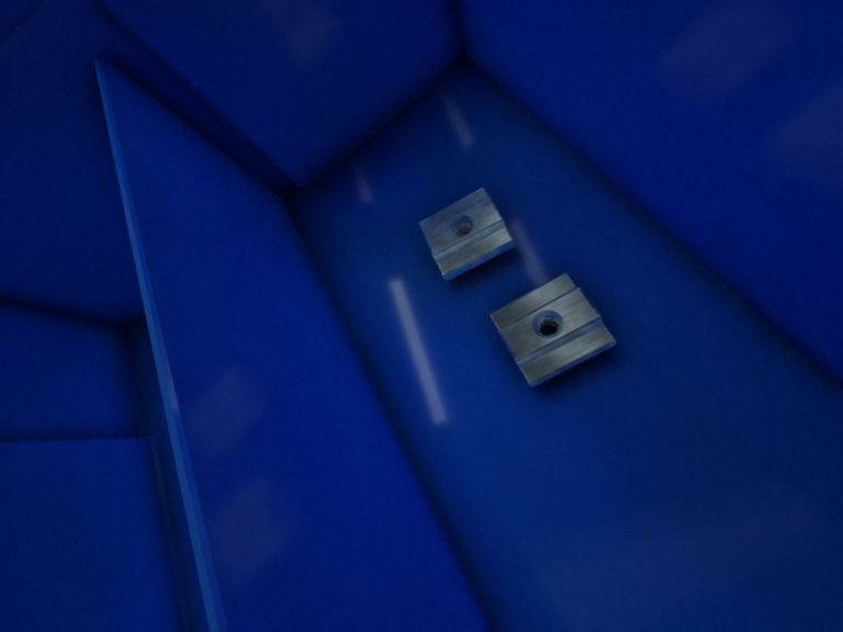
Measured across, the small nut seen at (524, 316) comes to 1.9 cm.
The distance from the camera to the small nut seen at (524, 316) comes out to 7.7 cm.
